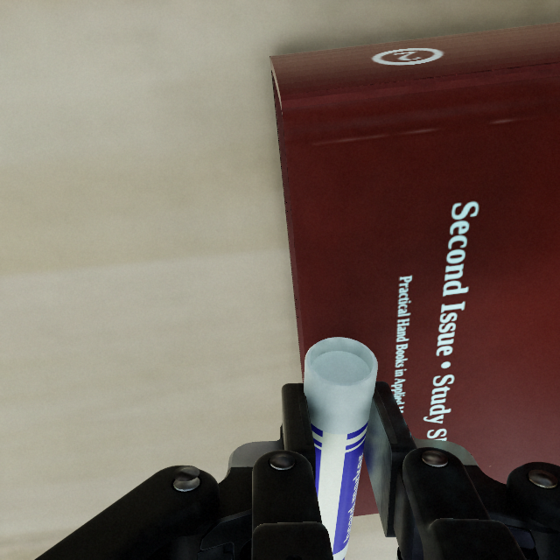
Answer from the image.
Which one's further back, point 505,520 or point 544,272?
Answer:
point 544,272
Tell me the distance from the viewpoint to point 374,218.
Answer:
153 millimeters
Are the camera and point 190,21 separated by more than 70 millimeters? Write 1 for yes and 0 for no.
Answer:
1
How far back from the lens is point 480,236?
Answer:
160 millimeters
